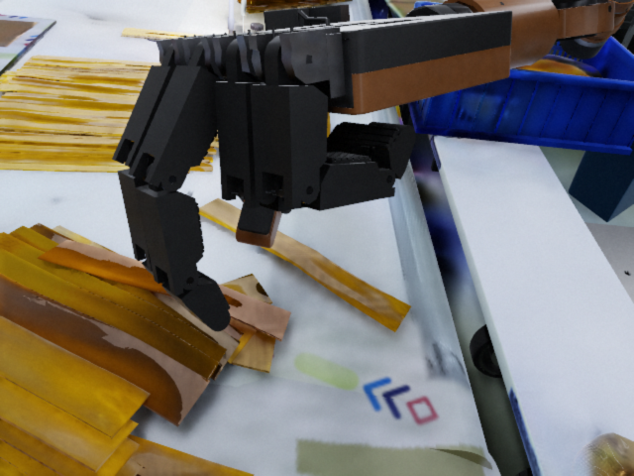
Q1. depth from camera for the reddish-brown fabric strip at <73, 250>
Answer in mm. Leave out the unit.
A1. 404

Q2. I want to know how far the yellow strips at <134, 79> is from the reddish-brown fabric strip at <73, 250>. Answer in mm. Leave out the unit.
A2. 300

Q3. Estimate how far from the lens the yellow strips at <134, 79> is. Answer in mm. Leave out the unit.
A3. 632

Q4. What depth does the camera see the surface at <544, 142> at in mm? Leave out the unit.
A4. 1295

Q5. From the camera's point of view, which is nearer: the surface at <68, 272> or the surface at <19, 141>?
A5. surface at <68, 272>

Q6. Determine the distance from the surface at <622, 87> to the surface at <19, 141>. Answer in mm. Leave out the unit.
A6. 1193

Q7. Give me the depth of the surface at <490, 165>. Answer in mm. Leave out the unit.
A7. 1207

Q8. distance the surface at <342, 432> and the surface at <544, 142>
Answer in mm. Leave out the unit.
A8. 1154

